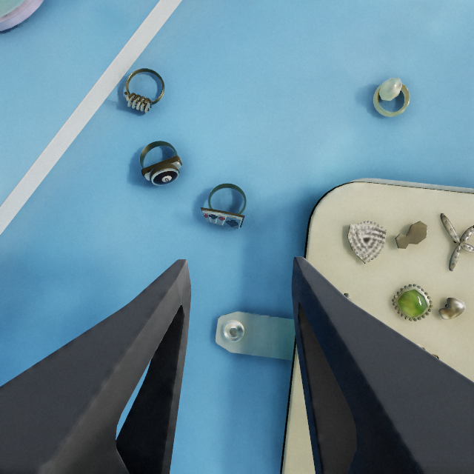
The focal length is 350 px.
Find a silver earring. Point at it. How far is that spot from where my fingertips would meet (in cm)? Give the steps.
Where the fingertips would meet: pixel (240, 272), depth ≈ 11.4 cm
Silver earring: pixel (368, 237), depth ≈ 15.3 cm
Ahead = object depth - fingertip depth = 15.3 - 11.4 = 3.9 cm
Right of the fingertips ≈ 5.7 cm
Down from the fingertips ≈ -1.2 cm
Straight-line distance = √(ahead² + right² + down²) = √(3.9² + 5.7² + (-1.2)²) = 7.0 cm
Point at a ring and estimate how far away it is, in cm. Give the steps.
Position in the image: (231, 218)
Edge pixels: (219, 224), (229, 183)
Size in pixels = √((229 - 219)² + (224 - 183)²) = 42 px
True size ≈ 2.2 cm
Depth = focal length × true size / size in pixels = 350 × 2.2 / 42 = 18.3 cm
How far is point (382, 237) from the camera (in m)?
0.153
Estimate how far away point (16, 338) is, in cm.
18.6
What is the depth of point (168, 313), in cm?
8.6
